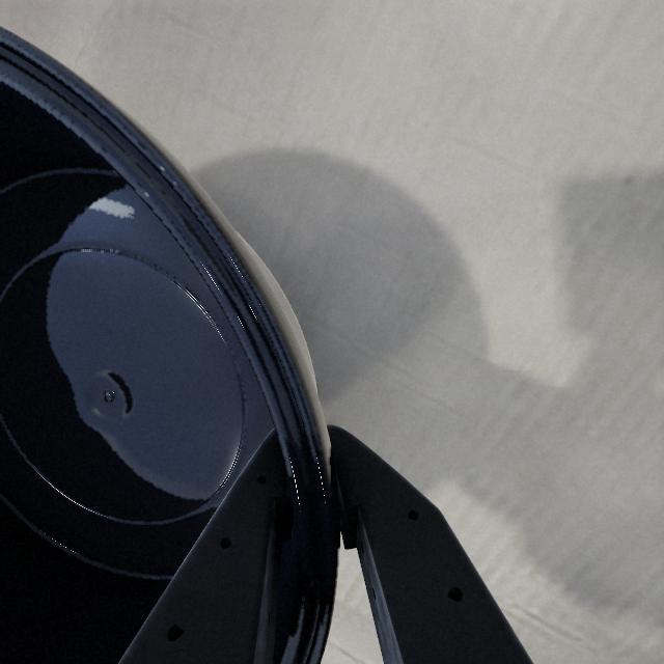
From the lens, the point at [590, 498] is about 12.0 cm away.
Measured from the camera, the point at [612, 657] is 13.0 cm away.
The straight-line distance between the point at [612, 657] and the point at [637, 15] is 20.9 cm.
The point at [493, 2] and the point at [110, 59] differ in depth, and the closer of them is the point at [493, 2].
Seen from the camera, the point at [245, 169] lies at a depth of 12.0 cm.
